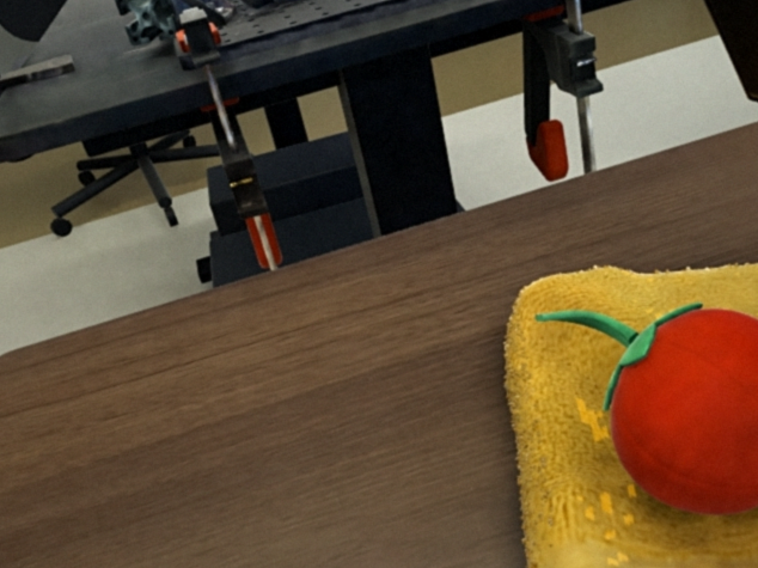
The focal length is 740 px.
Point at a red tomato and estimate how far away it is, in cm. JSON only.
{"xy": [670, 392], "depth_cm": 18.3}
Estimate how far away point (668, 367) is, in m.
0.186
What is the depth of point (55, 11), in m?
1.868
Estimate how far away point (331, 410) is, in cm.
29.2
